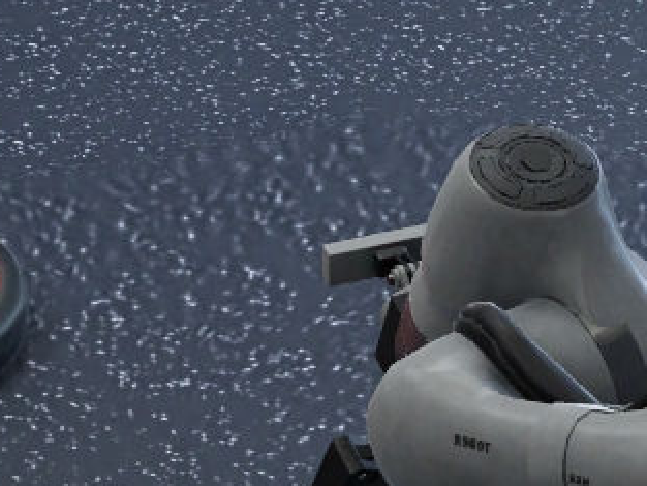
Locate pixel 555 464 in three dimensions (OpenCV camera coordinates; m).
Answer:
(0.113, 0.108, 1.858)

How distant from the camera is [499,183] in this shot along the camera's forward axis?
1975 mm

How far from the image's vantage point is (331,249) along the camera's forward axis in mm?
2191

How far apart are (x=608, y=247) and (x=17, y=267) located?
4.025 feet

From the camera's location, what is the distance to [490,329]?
1.935m

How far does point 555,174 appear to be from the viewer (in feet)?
6.499

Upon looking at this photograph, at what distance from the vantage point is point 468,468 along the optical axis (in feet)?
6.273

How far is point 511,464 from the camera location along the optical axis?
1.886m

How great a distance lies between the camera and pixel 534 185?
1.974 m

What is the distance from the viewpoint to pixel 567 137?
6.576 ft

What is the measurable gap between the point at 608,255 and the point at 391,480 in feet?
0.534

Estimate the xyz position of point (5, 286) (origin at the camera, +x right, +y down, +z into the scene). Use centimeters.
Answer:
(-25.8, 3.5, 311.1)

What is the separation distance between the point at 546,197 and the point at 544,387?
4.51 inches

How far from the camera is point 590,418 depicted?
6.084 feet

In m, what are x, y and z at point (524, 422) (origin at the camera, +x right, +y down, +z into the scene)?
(0.099, 0.089, 1.882)
